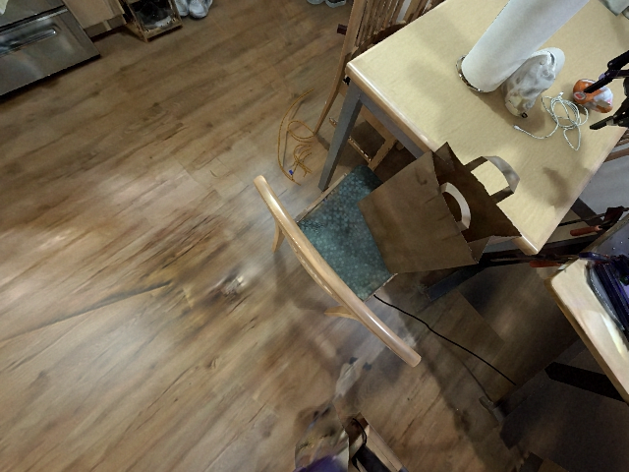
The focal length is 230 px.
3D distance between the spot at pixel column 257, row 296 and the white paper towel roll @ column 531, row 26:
133.7 cm
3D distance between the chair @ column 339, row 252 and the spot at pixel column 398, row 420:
99.1 cm
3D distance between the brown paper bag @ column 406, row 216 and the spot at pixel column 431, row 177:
14.8 cm
